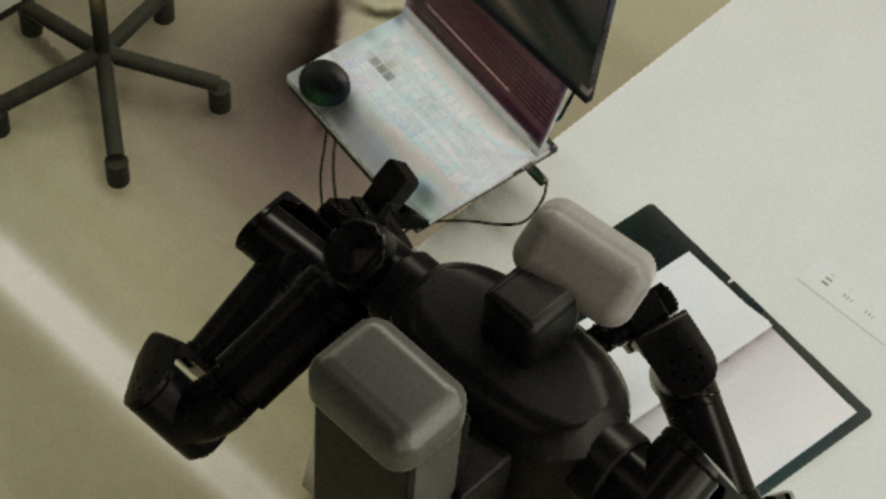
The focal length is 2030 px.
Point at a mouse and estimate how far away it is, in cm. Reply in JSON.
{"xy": [324, 85], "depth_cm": 313.7}
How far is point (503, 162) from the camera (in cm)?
311.0
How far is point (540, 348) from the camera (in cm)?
227.1
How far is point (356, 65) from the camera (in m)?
3.203
